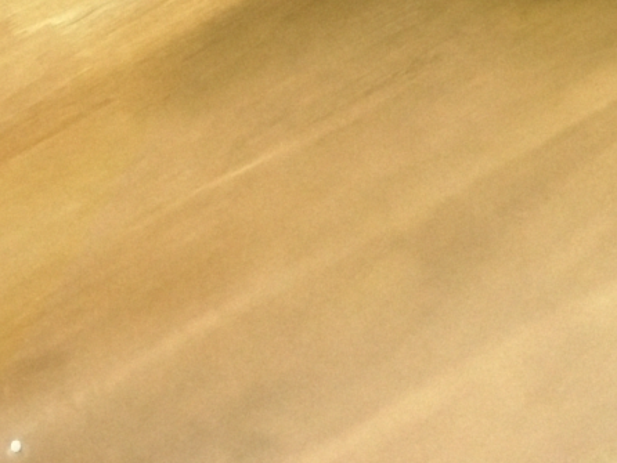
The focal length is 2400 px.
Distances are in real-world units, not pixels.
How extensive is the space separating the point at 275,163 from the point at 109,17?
0.479 feet

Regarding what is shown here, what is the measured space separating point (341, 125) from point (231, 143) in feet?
0.145

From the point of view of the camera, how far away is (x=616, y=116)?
0.817 meters

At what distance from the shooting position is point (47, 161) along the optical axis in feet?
3.040

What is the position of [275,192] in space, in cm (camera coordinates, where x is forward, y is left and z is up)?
(85.9, 1.2, 1.4)

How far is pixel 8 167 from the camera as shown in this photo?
36.75 inches

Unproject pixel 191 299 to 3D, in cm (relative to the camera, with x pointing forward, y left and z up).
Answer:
(83.5, 4.1, -2.4)

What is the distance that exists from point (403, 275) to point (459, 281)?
0.022 m

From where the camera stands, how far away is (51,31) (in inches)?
39.04

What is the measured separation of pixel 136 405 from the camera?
31.74 inches

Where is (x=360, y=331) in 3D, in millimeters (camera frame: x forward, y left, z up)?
(790, -17, -33)

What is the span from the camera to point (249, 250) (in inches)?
33.12

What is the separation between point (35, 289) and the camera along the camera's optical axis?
872 millimetres

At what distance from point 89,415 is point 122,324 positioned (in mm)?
41

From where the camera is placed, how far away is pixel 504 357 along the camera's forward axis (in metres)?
0.756

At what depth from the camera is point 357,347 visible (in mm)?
785
